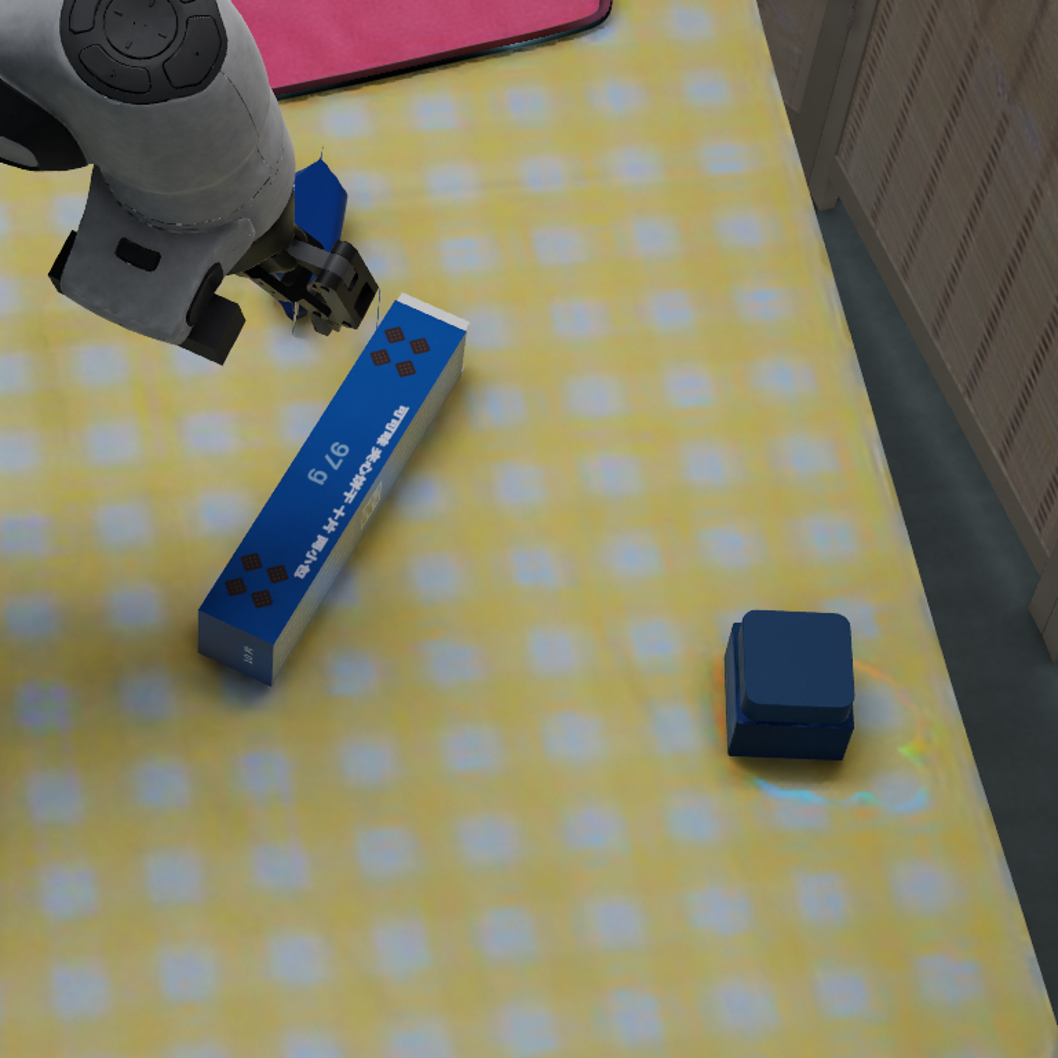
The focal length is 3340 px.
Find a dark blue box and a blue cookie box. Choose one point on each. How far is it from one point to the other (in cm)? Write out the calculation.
Dark blue box: at (783, 682), depth ≈ 180.3 cm
Blue cookie box: at (251, 610), depth ≈ 180.8 cm
Gap across the image ≈ 29.0 cm
Depth gap = 180.8 - 180.3 = 0.5 cm
Distance = √(gap across the image² + depth gap²) = √(29.0² + 0.5²) = 29.0 cm
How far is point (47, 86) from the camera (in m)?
1.454
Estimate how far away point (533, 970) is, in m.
1.760
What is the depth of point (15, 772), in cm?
179.6
